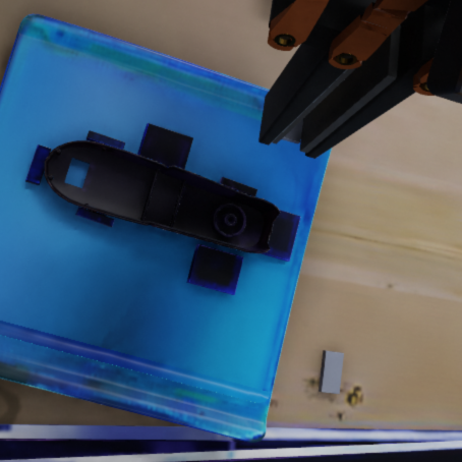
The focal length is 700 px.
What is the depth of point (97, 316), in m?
0.299
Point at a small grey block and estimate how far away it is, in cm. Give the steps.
Pixel: (328, 367)
Endpoints: (328, 392), (333, 351)
Apparent size = √((333 - 328)² + (392 - 351)²) = 41 px
True size ≈ 2.0 cm
Depth = focal length · true size / apparent size = 700 · 2.0 / 41 = 34.1 cm
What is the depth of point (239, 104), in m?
0.319
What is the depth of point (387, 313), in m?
0.356
